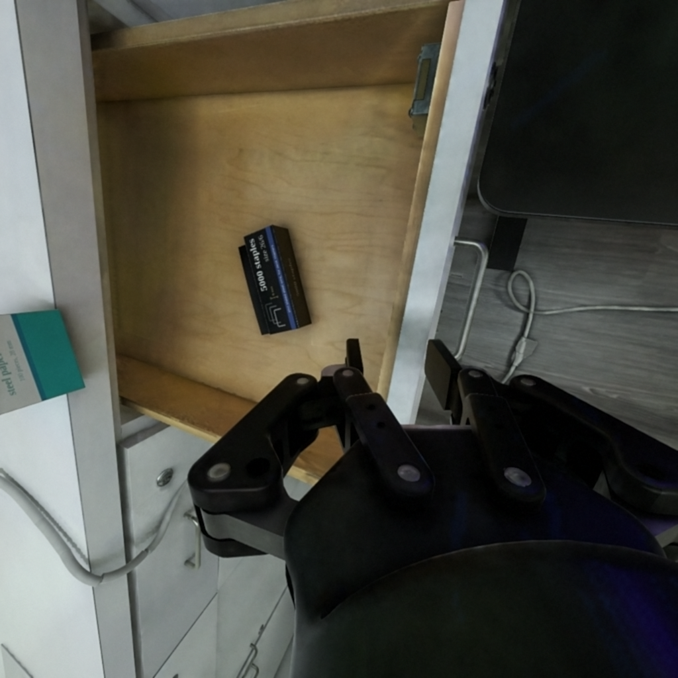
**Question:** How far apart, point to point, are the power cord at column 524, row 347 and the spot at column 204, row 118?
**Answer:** I'd say 926 millimeters.

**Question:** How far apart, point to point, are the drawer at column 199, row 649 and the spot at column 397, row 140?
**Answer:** I'd say 932 millimeters.

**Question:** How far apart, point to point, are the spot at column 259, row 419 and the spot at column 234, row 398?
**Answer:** I'd say 334 millimeters.

